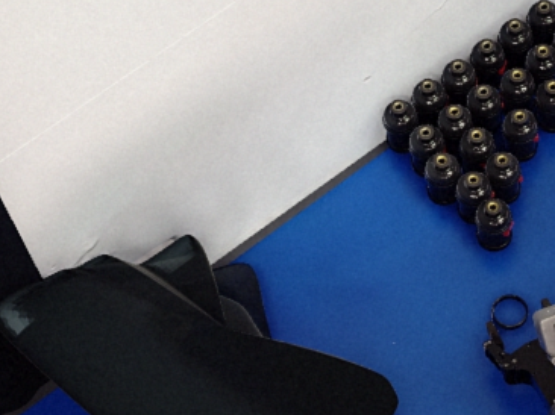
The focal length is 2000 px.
Input: Range to the black lamp holder @ [481, 191]?
Output: 2.2 metres.
Input: Along the viewing direction, how far away is point [181, 349]?
Output: 2.1 metres.
Input: What's the range from the camera to point [76, 327]?
Output: 2.1 metres.
Input: Depth estimate for point [125, 262], please.
Output: 2.1 metres.
Input: Let me know the depth of point [52, 303].
Output: 2.1 metres.
Input: What distance is point [396, 346] from the camera at?
Output: 2.2 metres.
Input: How distant is the black lamp holder @ [481, 191] from point [125, 262]?
Output: 0.4 metres.
